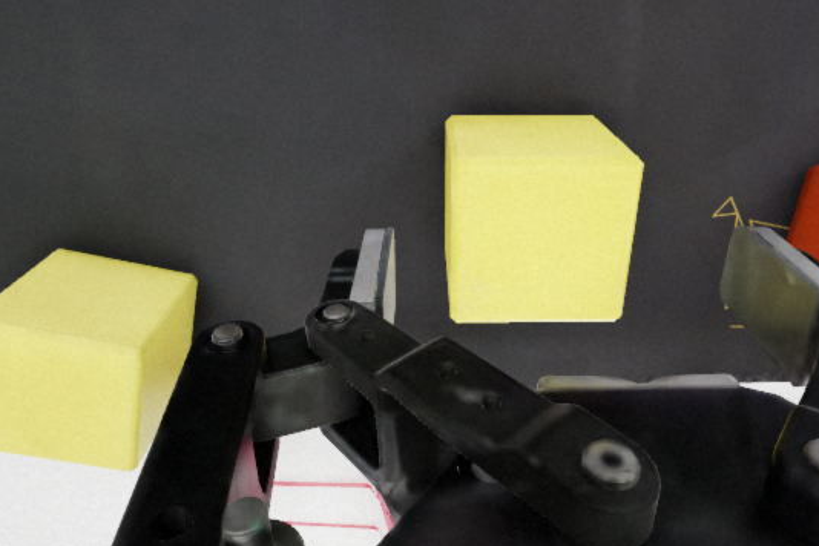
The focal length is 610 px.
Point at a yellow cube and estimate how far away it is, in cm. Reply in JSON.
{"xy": [549, 184], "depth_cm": 15.7}
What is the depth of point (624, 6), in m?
0.19
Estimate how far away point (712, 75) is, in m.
0.20
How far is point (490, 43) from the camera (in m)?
0.19
